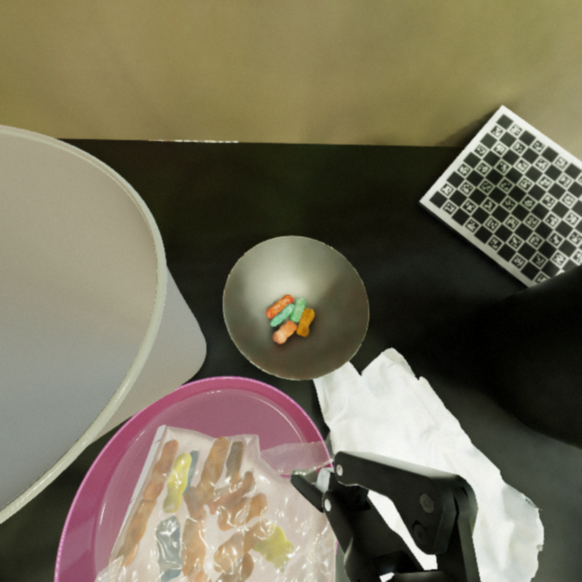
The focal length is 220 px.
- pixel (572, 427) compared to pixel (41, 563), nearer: pixel (41, 563)
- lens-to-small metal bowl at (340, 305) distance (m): 0.22
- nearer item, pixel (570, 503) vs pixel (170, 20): pixel (170, 20)
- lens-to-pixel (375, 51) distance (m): 0.24
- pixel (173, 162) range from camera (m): 0.27
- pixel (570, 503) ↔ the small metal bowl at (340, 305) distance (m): 0.31
